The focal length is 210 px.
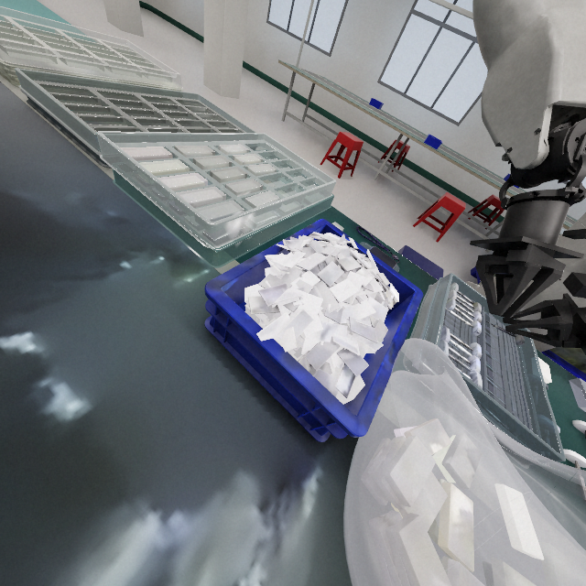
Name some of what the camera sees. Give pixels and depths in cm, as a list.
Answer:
- white rectangular card (346,371): 23.5 cm
- clear packing tray (297,179): 58.2 cm
- component tray (418,326): 42.3 cm

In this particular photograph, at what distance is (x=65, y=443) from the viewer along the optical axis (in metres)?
0.183

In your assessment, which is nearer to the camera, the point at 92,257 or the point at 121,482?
the point at 121,482

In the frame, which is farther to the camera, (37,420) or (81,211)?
(81,211)

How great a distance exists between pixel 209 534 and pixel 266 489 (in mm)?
56

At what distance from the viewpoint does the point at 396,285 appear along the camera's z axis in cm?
36.8

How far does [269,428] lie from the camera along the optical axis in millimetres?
240

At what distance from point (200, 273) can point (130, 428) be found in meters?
0.214

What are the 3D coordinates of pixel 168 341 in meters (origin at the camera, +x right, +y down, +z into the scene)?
(-0.156, 0.062, 0.261)

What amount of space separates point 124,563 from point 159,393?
0.392ft

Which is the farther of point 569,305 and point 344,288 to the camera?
point 569,305

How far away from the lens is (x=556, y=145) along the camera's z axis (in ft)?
0.825

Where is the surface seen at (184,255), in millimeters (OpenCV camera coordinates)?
(-183, -62, 350)

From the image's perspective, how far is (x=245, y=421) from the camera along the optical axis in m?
0.237

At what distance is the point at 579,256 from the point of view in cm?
27.0

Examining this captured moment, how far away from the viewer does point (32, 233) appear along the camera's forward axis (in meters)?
0.288

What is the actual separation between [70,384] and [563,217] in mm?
596

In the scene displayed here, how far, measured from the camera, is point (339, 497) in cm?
22.3
